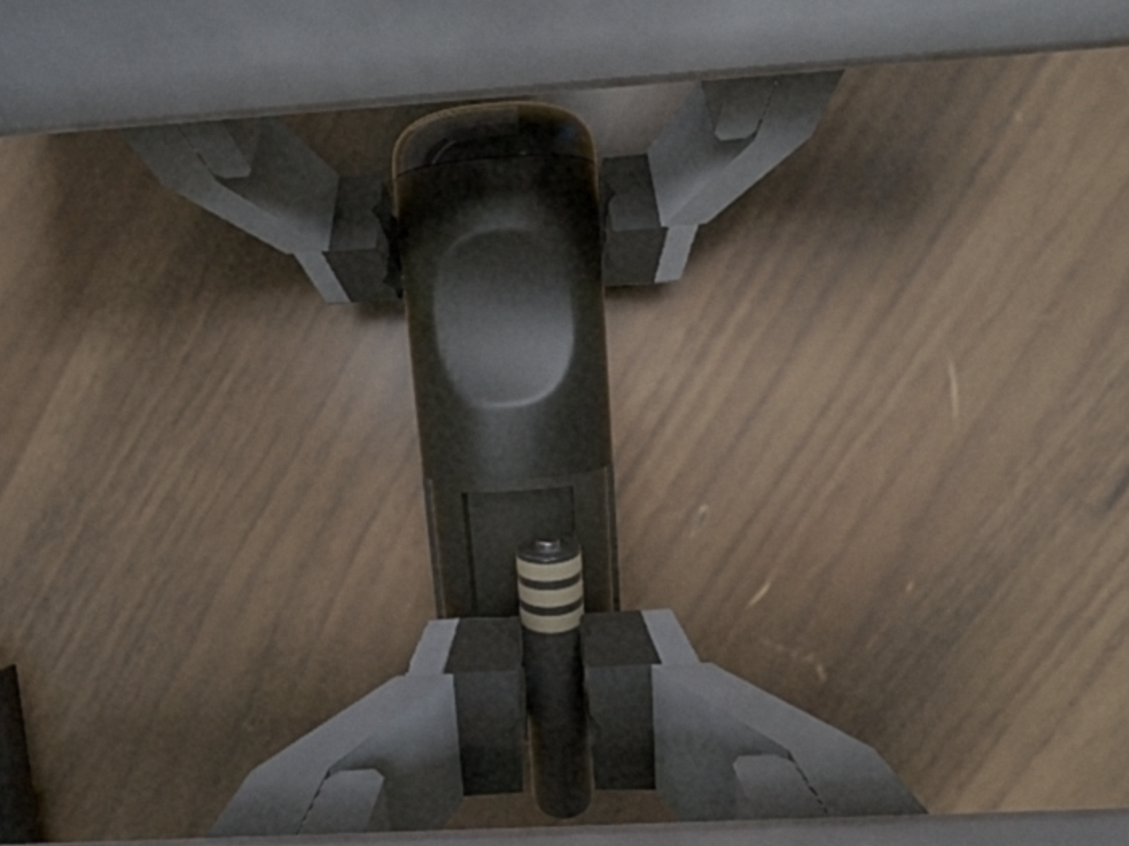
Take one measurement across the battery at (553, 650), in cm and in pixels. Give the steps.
Physical span ≈ 4.5 cm
Edges: (547, 535), (562, 818)
Apparent span = √((562 - 547)² + (818 - 535)²) = 283 px
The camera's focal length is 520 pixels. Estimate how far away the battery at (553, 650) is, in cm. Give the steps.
Distance from the camera = focal length × physical span / apparent span = 520 × 4.5 / 283 = 8.3 cm
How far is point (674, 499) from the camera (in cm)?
12.3
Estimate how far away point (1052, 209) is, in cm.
11.4
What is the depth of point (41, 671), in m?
0.131
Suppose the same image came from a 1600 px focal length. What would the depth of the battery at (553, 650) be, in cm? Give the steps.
Distance from the camera = focal length × physical span / apparent span = 1600 × 4.5 / 283 = 25.4 cm
